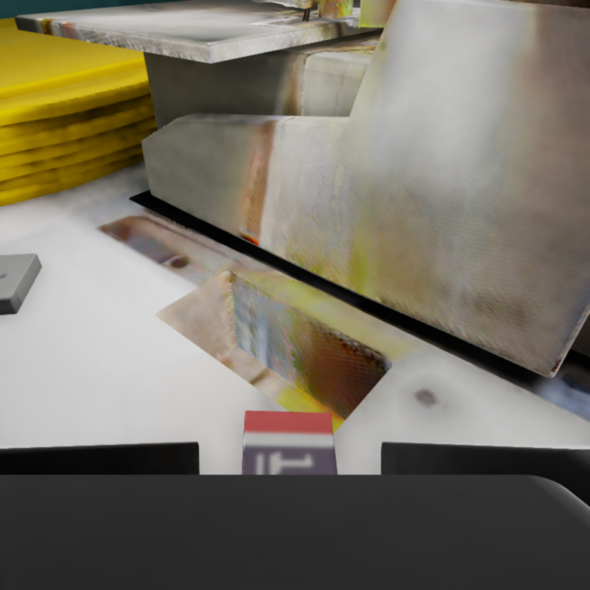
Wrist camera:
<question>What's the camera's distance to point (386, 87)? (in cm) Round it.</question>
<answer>Point (386, 87) appears at a camera distance of 13 centimetres.</answer>
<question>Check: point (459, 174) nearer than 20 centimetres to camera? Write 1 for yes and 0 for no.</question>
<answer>1</answer>
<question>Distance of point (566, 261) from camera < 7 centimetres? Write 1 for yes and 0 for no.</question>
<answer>0</answer>
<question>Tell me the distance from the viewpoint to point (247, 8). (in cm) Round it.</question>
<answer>The distance between the camera and point (247, 8) comes out to 20 centimetres.</answer>
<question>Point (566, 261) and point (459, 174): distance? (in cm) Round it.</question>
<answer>Measured in 3D, the distance from point (566, 261) to point (459, 174) is 4 centimetres.</answer>
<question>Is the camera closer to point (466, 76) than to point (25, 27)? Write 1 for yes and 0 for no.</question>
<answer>1</answer>
